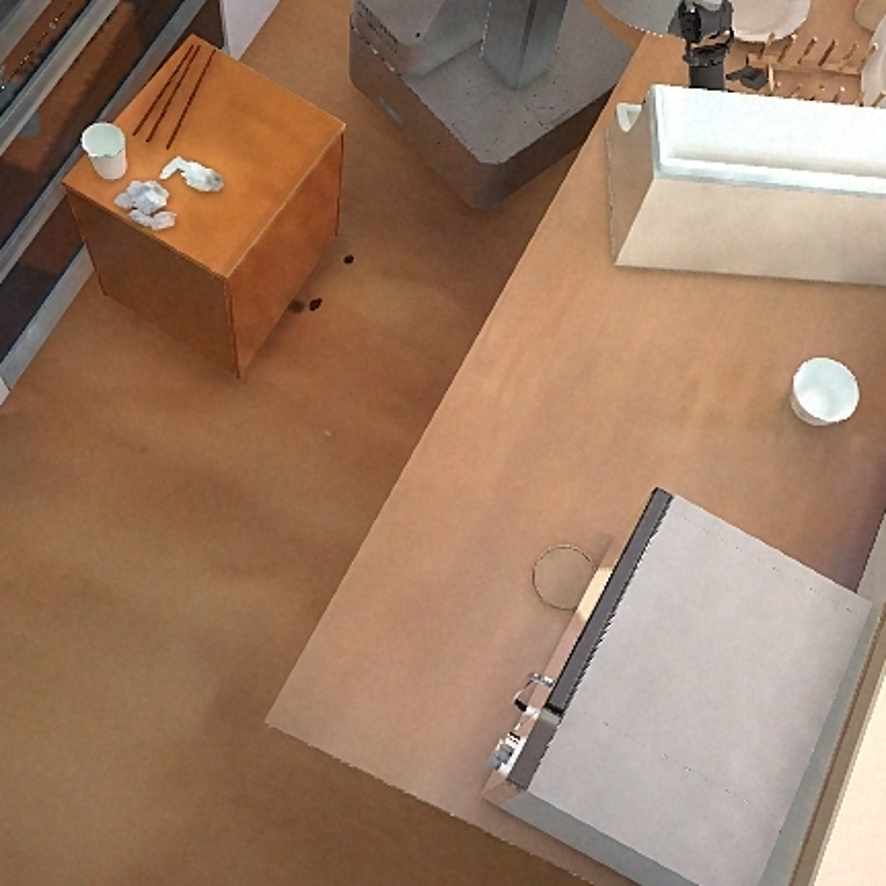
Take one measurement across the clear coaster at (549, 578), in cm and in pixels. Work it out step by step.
Real span ≈ 9.5 cm
Opposite edges: (547, 604), (575, 548)
Apparent span = sqrt((575 - 547)^2 + (604 - 548)^2) = 63 px
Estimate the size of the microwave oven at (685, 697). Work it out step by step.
Real span ≈ 46.1 cm
Opposite edges: (596, 861), (768, 547)
Apparent span = sqrt((768 - 596)^2 + (861 - 547)^2) = 358 px
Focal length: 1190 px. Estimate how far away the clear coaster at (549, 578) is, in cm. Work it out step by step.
Depth = focal length * real span / apparent span = 1190 * 9.5 / 63 = 179.4 cm
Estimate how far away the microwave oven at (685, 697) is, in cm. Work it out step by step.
Depth = focal length * real span / apparent span = 1190 * 46.1 / 358 = 153.2 cm
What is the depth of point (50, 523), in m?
2.412
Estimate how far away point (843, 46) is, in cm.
220.7
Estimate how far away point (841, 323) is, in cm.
200.1
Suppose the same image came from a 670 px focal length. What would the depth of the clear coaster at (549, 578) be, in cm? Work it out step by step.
Depth = focal length * real span / apparent span = 670 * 9.5 / 63 = 101.0 cm
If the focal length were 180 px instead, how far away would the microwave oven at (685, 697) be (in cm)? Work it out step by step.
Depth = focal length * real span / apparent span = 180 * 46.1 / 358 = 23.2 cm
